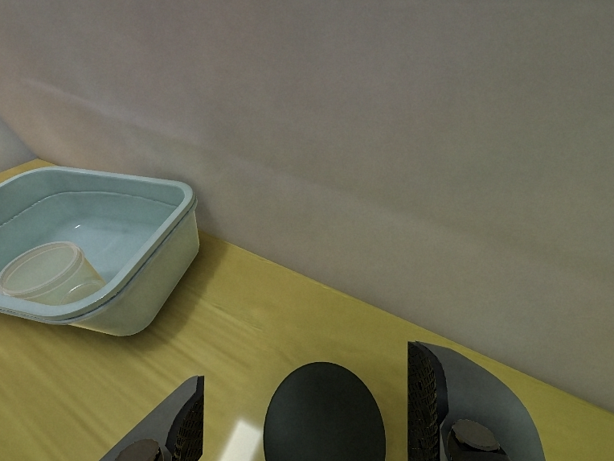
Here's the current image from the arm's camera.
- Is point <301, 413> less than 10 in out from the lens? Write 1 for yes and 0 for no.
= 1
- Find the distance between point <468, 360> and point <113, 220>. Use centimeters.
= 39.3
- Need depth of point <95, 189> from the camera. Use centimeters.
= 28.6
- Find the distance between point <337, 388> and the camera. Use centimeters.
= 13.5
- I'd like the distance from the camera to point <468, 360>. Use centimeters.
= 6.9
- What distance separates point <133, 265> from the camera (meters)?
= 0.182
